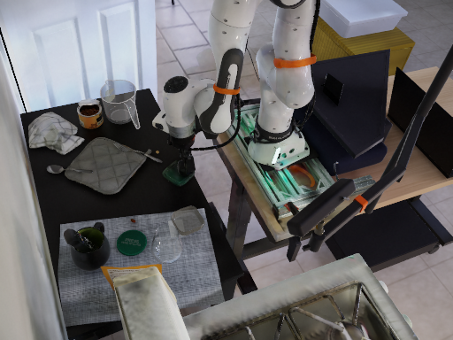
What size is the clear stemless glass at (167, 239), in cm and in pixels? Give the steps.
True size ≈ 11.0 cm
Endpoints: (167, 224), (167, 263)
Size in pixels = 263 - 224 = 39 px
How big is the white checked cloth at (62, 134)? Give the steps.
True size ≈ 20.6 cm
Endpoints: (28, 127), (84, 139)
Size in pixels = √((84 - 28)² + (139 - 127)²) = 57 px
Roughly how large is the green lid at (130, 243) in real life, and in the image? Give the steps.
True size ≈ 8.7 cm
Endpoints: (116, 243), (146, 243)
Size in pixels = 146 - 116 = 30 px
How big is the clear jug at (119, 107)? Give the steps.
True size ≈ 16.5 cm
Endpoints: (116, 79), (121, 123)
Size in pixels = √((121 - 116)² + (123 - 79)²) = 44 px
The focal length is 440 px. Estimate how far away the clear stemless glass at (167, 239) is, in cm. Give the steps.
Depth = focal length × true size / size in pixels = 440 × 11.0 / 39 = 124.1 cm
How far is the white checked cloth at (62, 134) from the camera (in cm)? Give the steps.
Depth = focal length × true size / size in pixels = 440 × 20.6 / 57 = 159.0 cm
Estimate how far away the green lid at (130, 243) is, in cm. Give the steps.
Depth = focal length × true size / size in pixels = 440 × 8.7 / 30 = 127.6 cm
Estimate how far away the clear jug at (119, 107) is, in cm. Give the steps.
Depth = focal length × true size / size in pixels = 440 × 16.5 / 44 = 165.0 cm
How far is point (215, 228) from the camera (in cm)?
137.8
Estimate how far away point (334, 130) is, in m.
1.529
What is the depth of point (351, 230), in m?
2.087
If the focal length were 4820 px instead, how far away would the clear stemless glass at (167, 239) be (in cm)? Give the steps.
Depth = focal length × true size / size in pixels = 4820 × 11.0 / 39 = 1359.5 cm
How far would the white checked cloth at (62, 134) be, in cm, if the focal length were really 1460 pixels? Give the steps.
Depth = focal length × true size / size in pixels = 1460 × 20.6 / 57 = 527.6 cm
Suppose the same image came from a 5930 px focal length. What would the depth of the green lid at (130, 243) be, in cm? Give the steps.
Depth = focal length × true size / size in pixels = 5930 × 8.7 / 30 = 1719.7 cm
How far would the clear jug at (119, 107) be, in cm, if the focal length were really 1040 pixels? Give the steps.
Depth = focal length × true size / size in pixels = 1040 × 16.5 / 44 = 390.0 cm
